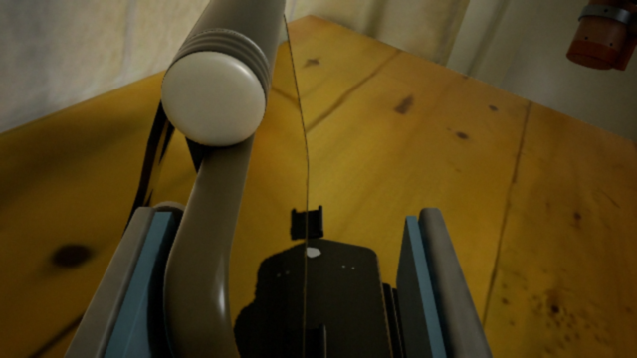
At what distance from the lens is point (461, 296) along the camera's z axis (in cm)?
8.0

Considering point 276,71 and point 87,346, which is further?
point 276,71

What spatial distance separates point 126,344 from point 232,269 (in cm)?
1.9

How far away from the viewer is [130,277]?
0.084 m

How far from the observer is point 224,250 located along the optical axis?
3.23 inches

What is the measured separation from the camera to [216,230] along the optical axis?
8.5 centimetres

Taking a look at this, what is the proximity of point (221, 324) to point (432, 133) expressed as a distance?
35.9cm

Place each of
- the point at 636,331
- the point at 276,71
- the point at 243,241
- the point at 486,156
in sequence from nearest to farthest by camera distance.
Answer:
1. the point at 243,241
2. the point at 276,71
3. the point at 636,331
4. the point at 486,156

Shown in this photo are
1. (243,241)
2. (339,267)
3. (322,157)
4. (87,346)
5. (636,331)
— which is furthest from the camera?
(322,157)

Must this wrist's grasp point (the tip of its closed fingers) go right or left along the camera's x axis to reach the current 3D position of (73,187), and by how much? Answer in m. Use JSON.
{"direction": "left", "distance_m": 0.117}

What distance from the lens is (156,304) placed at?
0.087 metres

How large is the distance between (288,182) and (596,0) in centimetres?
56.7

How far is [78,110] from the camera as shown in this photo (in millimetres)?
310

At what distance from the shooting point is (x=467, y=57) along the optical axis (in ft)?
3.355

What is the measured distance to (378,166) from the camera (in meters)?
0.348

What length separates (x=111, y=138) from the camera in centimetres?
29.5

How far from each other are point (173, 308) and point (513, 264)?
259 millimetres

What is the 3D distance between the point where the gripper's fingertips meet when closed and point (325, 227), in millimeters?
176

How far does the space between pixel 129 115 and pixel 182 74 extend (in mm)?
243

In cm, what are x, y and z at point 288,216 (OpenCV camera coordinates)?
(-0.9, 1.2, 15.8)

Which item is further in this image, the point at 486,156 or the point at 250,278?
the point at 486,156

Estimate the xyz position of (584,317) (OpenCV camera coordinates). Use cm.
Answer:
(14.4, 7.5, 27.2)

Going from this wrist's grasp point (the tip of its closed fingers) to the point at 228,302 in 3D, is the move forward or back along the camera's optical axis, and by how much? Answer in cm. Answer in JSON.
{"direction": "back", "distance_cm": 2.5}

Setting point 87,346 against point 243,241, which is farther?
point 243,241

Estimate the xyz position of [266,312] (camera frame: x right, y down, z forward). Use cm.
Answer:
(-1.1, 2.9, 10.8)

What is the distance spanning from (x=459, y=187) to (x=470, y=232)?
50mm

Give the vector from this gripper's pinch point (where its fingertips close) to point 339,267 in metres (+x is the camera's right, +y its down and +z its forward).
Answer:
(0.015, 0.025, 0.120)
